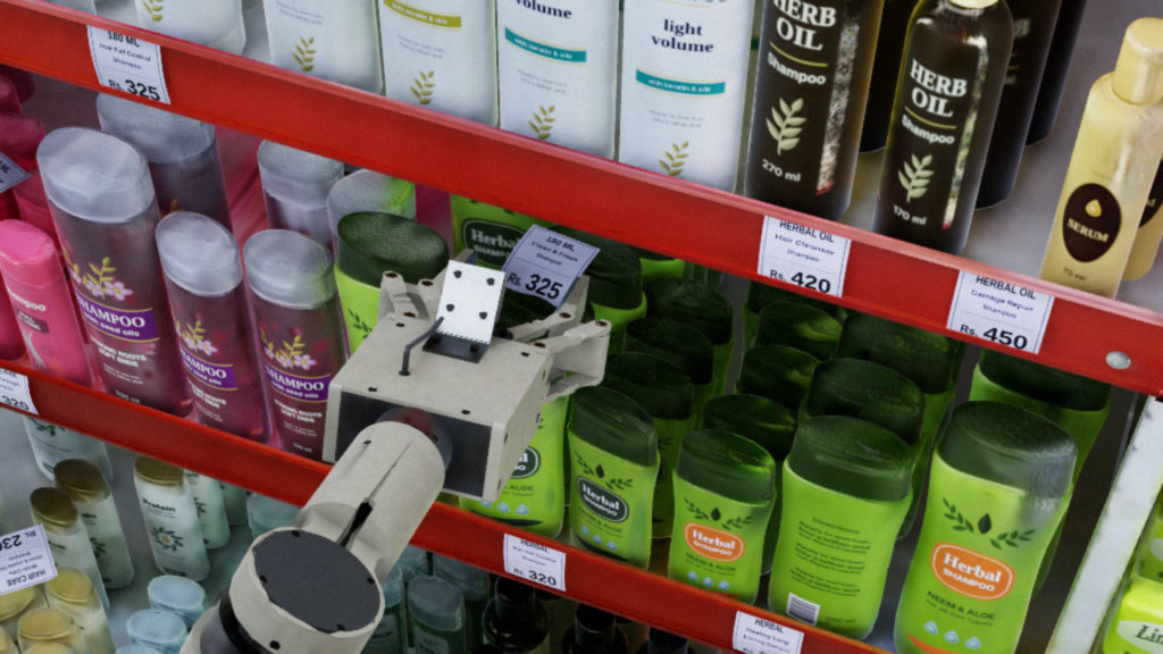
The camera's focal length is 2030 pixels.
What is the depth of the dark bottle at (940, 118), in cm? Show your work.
Real size ≈ 4.3 cm
Edges: (892, 107), (992, 131)
Size in the image = √((992 - 892)² + (131 - 107)²) = 103 px
Distance from the camera = focal length · real size / size in the image = 2030 · 4.3 / 103 = 84.7 cm
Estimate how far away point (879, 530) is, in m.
1.058
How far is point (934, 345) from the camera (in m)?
1.068
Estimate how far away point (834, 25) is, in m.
0.825
